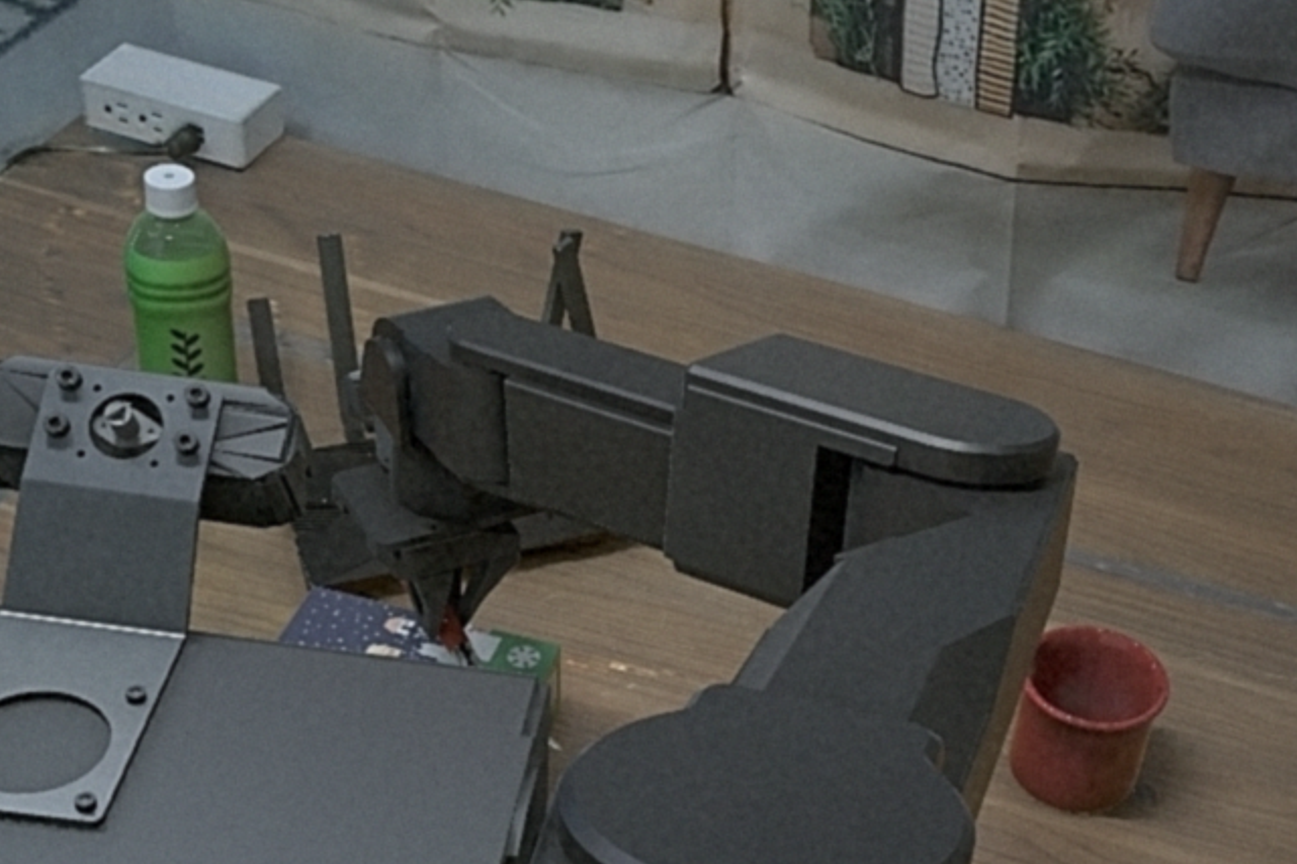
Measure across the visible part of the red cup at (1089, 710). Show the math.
Actual size ~ 11.4 cm
Opposite edges: (1055, 807), (1117, 633)
Apparent size = sqrt((1117 - 1055)**2 + (807 - 633)**2) = 185 px
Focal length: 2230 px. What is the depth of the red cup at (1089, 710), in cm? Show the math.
Distance = focal length * actual size / apparent size = 2230 * 11.4 / 185 = 137.4 cm
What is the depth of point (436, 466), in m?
1.142
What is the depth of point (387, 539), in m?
1.147
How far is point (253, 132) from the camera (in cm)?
177.3
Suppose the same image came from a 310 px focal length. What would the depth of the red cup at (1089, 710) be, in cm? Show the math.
Distance = focal length * actual size / apparent size = 310 * 11.4 / 185 = 19.1 cm
